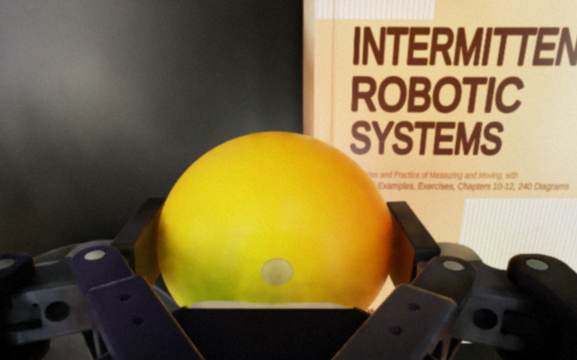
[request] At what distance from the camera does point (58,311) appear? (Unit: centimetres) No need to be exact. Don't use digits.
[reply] Eleven centimetres
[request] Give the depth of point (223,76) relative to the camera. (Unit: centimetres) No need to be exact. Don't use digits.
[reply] Thirty-one centimetres
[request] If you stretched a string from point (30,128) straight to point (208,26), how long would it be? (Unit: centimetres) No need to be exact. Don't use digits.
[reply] Fifteen centimetres
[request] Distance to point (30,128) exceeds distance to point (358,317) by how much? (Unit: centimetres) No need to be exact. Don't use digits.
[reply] Twenty-three centimetres
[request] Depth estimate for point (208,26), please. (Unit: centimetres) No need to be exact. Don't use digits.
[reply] Thirty centimetres
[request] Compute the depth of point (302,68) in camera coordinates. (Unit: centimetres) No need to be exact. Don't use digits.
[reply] Thirty-one centimetres
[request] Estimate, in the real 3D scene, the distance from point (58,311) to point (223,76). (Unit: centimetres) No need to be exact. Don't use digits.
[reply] Twenty-two centimetres
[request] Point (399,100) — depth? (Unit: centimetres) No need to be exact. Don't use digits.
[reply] Twenty-seven centimetres
